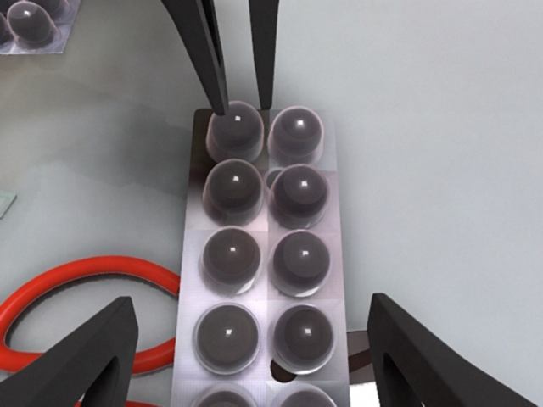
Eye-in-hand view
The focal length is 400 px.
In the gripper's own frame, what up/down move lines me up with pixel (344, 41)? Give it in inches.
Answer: The gripper's vertical error to pixel (344, 41), expressed in its own frame, is 1.5 in up.
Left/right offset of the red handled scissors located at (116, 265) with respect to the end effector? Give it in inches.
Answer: Compared with the fingertips, the red handled scissors located at (116, 265) sits off to the side by 2.4 in left.
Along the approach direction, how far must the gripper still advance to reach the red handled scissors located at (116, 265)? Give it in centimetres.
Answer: The approach depth from the fingertips to the red handled scissors located at (116, 265) is about 5.7 cm.
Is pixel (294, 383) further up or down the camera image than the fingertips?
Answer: Pixel (294, 383) is further down in the camera image.
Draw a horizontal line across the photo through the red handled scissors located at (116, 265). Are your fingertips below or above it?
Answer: The fingertips appear below the red handled scissors located at (116, 265) in the photo.
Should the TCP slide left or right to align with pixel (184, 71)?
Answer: To bring the tool in line with pixel (184, 71), nudge it left.
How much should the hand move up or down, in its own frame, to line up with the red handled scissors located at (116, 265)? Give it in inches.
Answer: The gripper's vertical error to the red handled scissors located at (116, 265), expressed in its own frame, is 1.2 in down.
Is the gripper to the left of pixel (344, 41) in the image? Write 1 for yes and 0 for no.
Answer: 1
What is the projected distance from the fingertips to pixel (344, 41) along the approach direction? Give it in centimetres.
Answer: In the pointing direction, the distance still to close between the jaws and pixel (344, 41) is 20.0 cm.
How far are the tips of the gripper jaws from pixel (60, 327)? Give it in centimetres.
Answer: The distance separating pixel (60, 327) from the fingertips is 10.6 cm.
